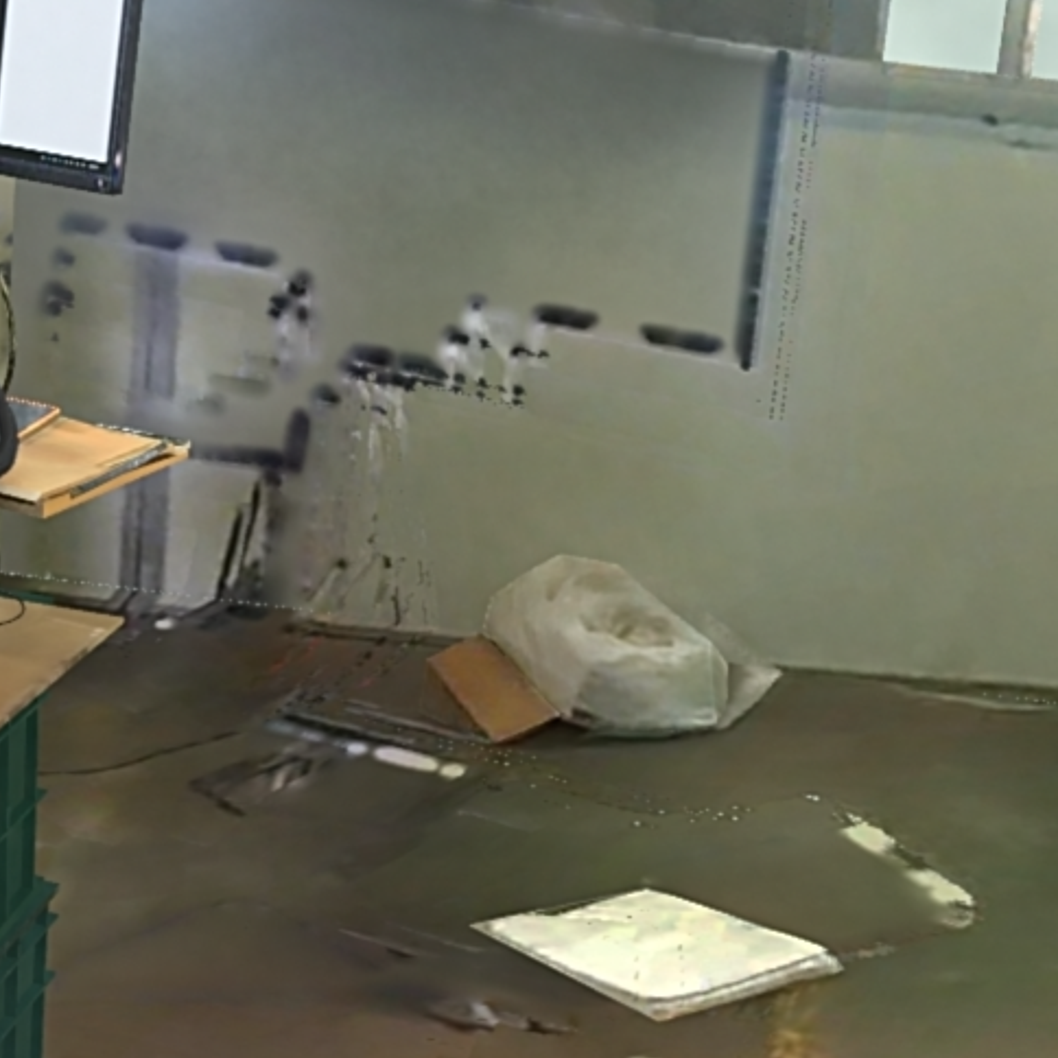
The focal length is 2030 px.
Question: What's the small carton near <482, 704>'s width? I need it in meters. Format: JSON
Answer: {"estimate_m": 0.18}

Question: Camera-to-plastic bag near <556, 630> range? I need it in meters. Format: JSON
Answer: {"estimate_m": 3.09}

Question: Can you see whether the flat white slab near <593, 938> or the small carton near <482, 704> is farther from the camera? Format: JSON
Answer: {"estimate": "small carton"}

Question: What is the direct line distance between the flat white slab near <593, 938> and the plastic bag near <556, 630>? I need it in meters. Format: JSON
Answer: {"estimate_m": 0.66}

